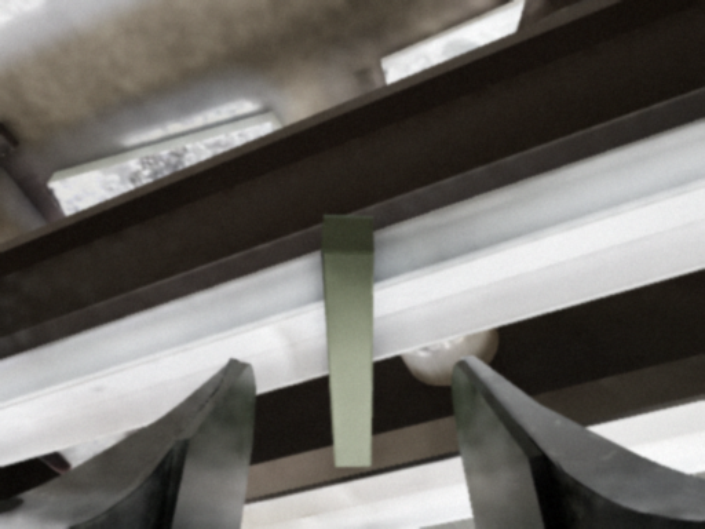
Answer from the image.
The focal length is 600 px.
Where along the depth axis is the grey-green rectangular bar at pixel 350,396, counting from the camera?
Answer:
0.166 m
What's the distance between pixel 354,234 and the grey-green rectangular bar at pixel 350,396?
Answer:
0.051 m
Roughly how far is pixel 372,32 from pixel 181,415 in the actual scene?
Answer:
0.261 m
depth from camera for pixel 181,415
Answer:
0.105 m
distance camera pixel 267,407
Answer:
0.303 m
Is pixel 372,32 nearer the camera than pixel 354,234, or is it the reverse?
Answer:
pixel 354,234
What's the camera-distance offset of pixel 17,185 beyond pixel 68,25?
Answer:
0.063 m
